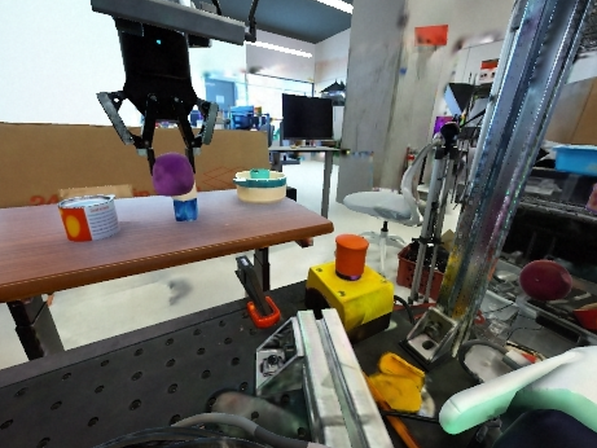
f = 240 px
Question: How far from the camera would you say the cream pot at x=249, y=187 is?
Answer: ~535 mm

Question: Find the depth of point x=64, y=251.
Answer: ~330 mm

Question: Next, the distance between the purple ball at x=172, y=165 and point x=75, y=303.
Answer: ~1545 mm

Question: What's the camera depth reading for the purple ball at x=172, y=165?
Answer: ~319 mm

